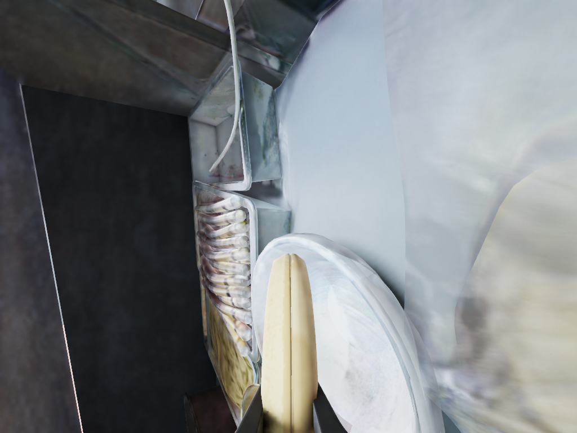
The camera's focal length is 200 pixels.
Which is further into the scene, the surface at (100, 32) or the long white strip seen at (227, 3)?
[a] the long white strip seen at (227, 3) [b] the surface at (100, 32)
b
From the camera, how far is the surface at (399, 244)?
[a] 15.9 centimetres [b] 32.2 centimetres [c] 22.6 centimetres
a
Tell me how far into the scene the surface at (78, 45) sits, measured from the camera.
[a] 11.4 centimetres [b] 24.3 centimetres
b
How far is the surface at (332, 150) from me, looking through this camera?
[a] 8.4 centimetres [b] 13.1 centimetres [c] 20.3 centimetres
c
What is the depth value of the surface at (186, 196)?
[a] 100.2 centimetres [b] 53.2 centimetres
b
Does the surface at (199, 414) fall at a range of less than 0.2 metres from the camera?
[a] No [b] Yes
a
